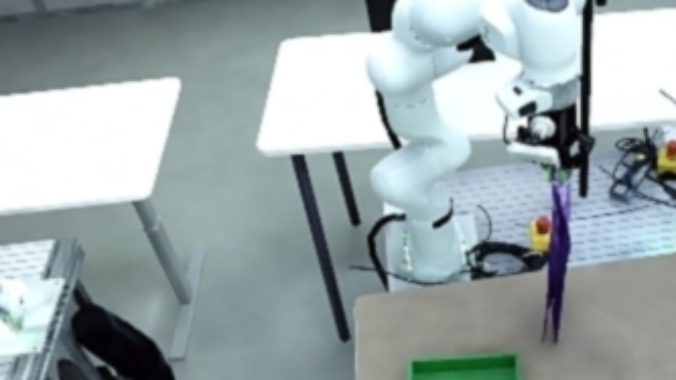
Q: Range to the black bag at (153, 366)? Measure in cm. Round it. Don't use digits.
A: two hundred forty-seven centimetres
Q: Is the distance from the camera to the spot at pixel (650, 338) smaller than the distance from the camera to the polo shirt at (559, 210)?
A: nope
Q: Does the camera see the spot at pixel (628, 246) at a greater distance than the spot at pixel (297, 275)?
A: nope
Q: I'd like the distance from the camera to the spot at pixel (476, 1). Measure in cm. Round it. Don't use digits.
A: one hundred forty-seven centimetres
Q: The spot at pixel (672, 297) is how far from the camera? Measure in cm. Round it. Don't use digits.
A: one hundred seventy-eight centimetres
Q: Estimate depth: the spot at pixel (331, 330). Measure in cm. Round it. Don't use digits.
A: three hundred five centimetres
Q: So how far away from us is the spot at pixel (443, 295) in this picture? Measure in cm. Round it. Don't use digits.
A: one hundred ninety-two centimetres
Q: Find the distance between the spot at pixel (443, 295) and the spot at pixel (297, 275). Measure in cm. Round it. Don't use digits.
A: one hundred forty-four centimetres
